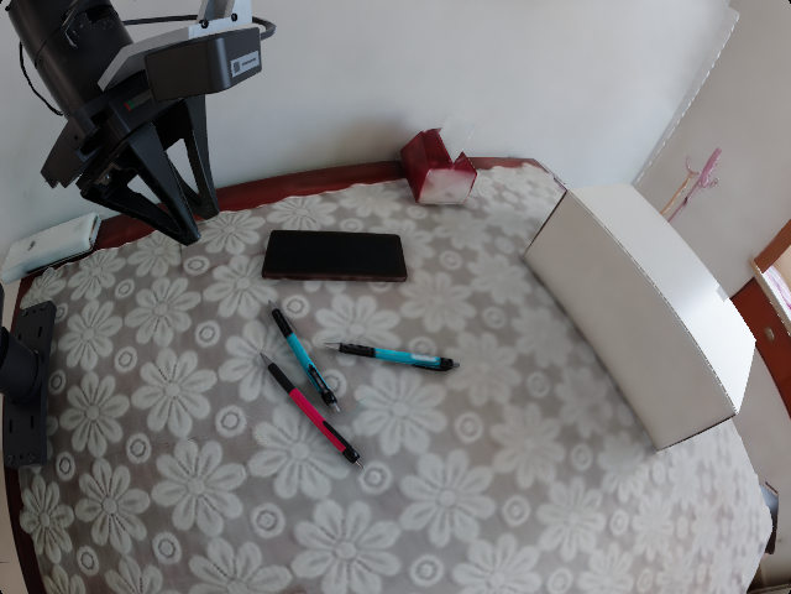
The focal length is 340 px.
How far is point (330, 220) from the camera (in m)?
0.440
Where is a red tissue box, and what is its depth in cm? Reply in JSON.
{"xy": [450, 182], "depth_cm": 46.6}
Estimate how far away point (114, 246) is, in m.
0.350
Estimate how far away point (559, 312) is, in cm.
42.1
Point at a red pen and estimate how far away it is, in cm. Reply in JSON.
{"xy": [345, 447], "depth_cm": 26.7}
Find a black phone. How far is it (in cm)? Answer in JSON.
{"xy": [349, 265], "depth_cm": 39.0}
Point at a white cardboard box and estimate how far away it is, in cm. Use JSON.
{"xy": [604, 266], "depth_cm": 35.8}
